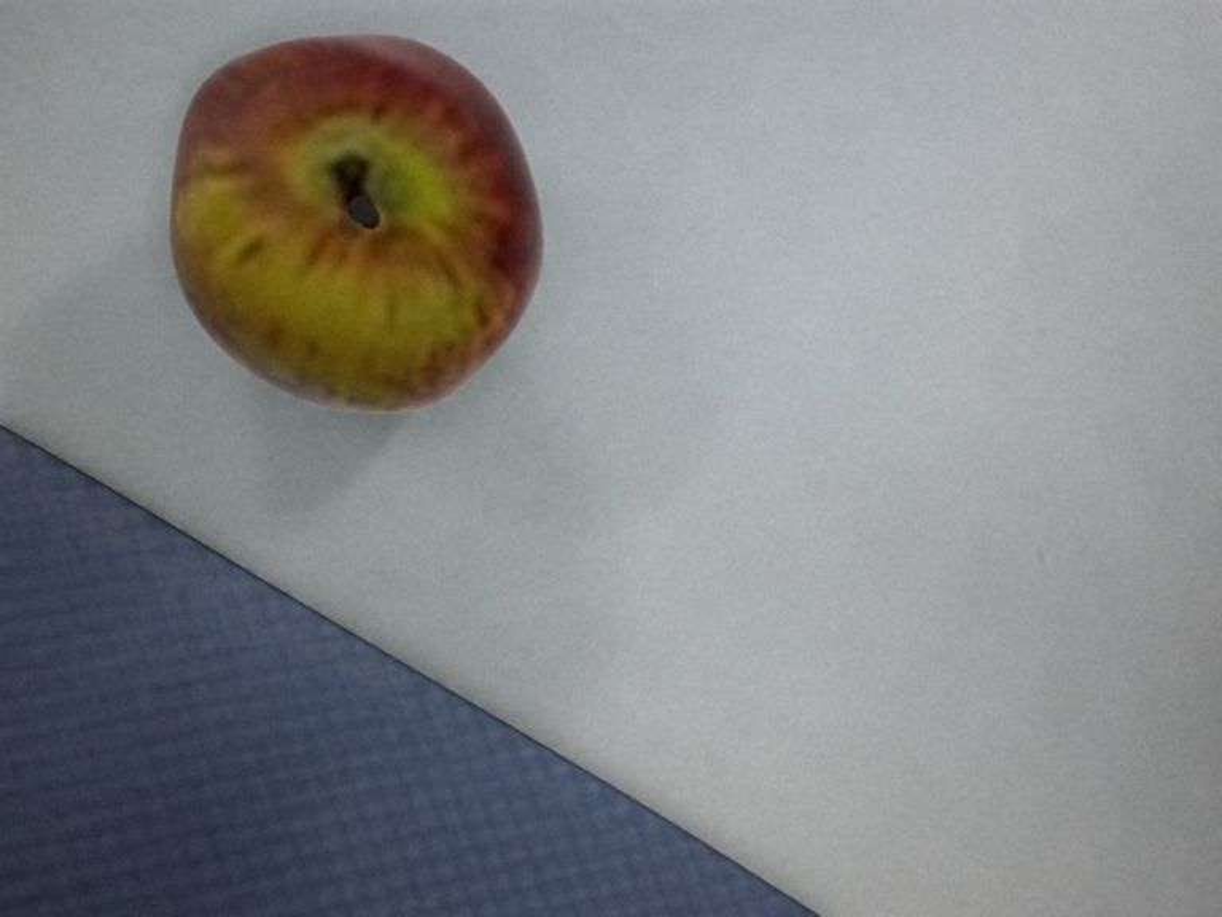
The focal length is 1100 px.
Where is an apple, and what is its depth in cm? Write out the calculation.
Position in the image: (355, 206)
Endpoints: (356, 33), (356, 412)
Size in pixels = 412 - 33 = 379 px
True size ~ 7.0 cm
Distance = focal length * true size / size in pixels = 1100 * 7.0 / 379 = 20.3 cm
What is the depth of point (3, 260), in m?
0.253
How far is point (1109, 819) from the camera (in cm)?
27.9
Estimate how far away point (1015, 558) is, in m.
0.287
